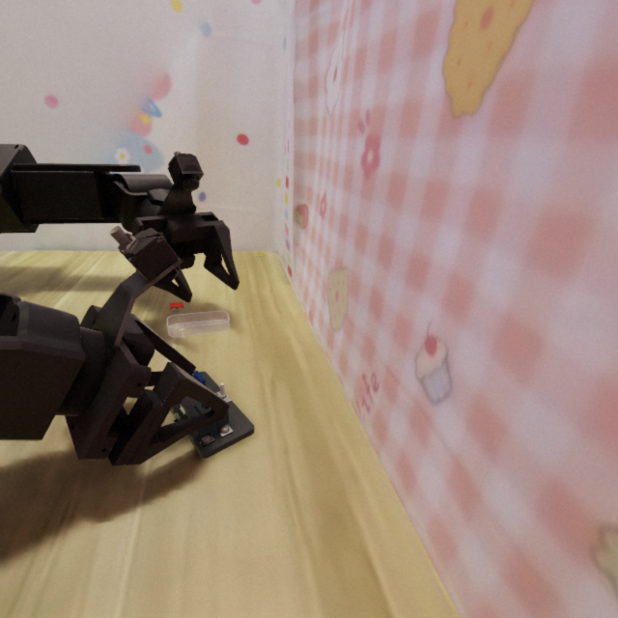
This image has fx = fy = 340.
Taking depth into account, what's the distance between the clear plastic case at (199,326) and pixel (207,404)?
187 millimeters.

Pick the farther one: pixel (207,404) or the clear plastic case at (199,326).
The clear plastic case at (199,326).

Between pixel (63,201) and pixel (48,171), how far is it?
38 millimeters.

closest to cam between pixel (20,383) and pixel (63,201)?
Pixel (20,383).

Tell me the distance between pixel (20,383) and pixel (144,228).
252 millimeters.

